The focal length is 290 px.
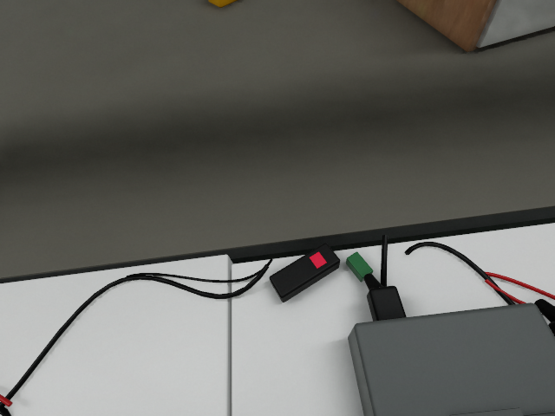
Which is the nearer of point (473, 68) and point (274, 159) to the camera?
point (274, 159)

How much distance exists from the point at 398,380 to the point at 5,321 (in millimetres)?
337

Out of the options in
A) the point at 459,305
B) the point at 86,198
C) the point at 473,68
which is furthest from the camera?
the point at 473,68

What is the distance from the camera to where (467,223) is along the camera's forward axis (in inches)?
11.05

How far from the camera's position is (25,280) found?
297mm

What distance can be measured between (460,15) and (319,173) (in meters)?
0.32

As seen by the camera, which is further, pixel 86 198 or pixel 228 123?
pixel 228 123

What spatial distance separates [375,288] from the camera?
21.6 cm

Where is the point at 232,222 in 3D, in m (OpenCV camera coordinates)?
(-0.046, 0.015, 0.292)

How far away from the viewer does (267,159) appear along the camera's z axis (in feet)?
1.10

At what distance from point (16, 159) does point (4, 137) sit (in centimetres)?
6.5

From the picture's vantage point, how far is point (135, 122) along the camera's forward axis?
40.0cm

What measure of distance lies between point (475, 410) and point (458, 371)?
19 millimetres

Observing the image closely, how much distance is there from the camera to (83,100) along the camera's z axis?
0.45 meters

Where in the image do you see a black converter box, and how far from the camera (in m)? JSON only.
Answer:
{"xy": [293, 280], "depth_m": 0.241}

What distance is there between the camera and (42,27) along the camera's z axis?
618 mm

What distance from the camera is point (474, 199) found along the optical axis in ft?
0.91

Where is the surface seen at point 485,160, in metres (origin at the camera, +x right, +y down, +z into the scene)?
(0.219, -0.050, 0.302)
